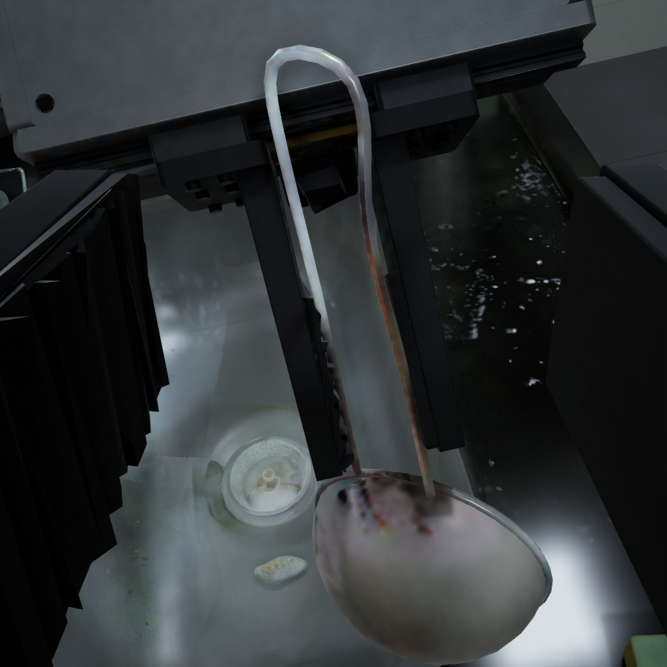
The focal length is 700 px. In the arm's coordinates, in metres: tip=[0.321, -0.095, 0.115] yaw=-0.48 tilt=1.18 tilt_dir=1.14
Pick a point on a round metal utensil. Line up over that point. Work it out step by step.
Round metal utensil: at (419, 540)
Spot straight below the gripper: (415, 630)
Error right in the picture ≈ 0.003 m
Error up in the picture ≈ 0.017 m
Picture right, in the arm's axes = (cos(yaw), sin(yaw)) = (cos(-0.48), sin(-0.48)) = (0.887, -0.462)
Picture up, in the arm's axes = (-sin(yaw), cos(yaw)) = (0.462, 0.887)
Move = error right × picture right + error up × picture up = 0.003 × (0.887, -0.462) + 0.017 × (0.462, 0.887) = (0.011, 0.014) m
Target = tip + move = (0.321, -0.095) + (0.011, 0.014) = (0.332, -0.081) m
Distance to move = √(0.011² + 0.014²) = 0.018 m
Lined up already (within 0.02 m)? 0.018 < 0.02, so yes
